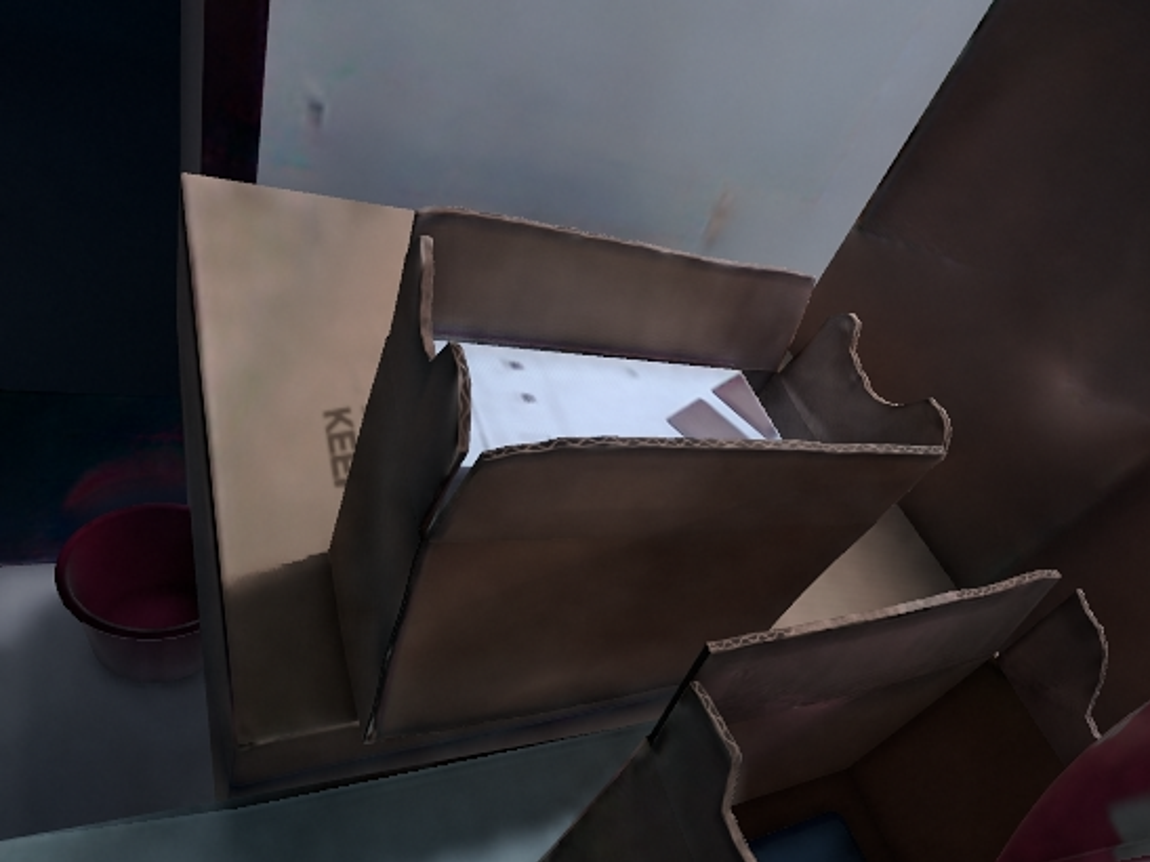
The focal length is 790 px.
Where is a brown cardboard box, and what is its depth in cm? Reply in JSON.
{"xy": [575, 568], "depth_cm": 30.6}
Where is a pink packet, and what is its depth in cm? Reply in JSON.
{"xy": [1142, 808], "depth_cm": 17.3}
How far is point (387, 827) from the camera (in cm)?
36.6
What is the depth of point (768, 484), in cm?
30.3
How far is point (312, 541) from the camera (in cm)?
40.6
